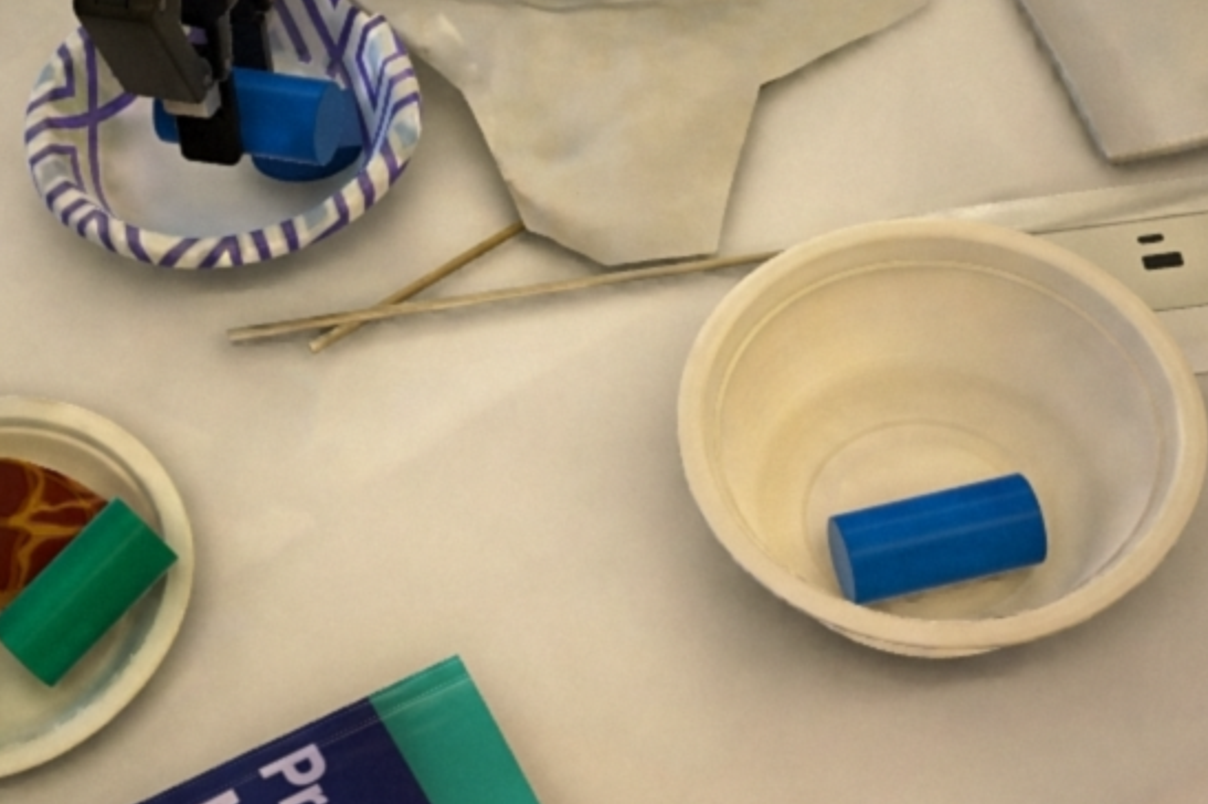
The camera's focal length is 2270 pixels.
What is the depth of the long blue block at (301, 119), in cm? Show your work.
Physical size ~ 3.8 cm
Opposite edges: (238, 110), (342, 125)
Size in the image = sqrt((342 - 238)**2 + (125 - 110)**2) = 105 px
Distance = focal length * physical size / size in the image = 2270 * 3.8 / 105 = 82.2 cm
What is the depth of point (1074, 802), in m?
0.675
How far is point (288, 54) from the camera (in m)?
0.881
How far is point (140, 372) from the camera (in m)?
0.819
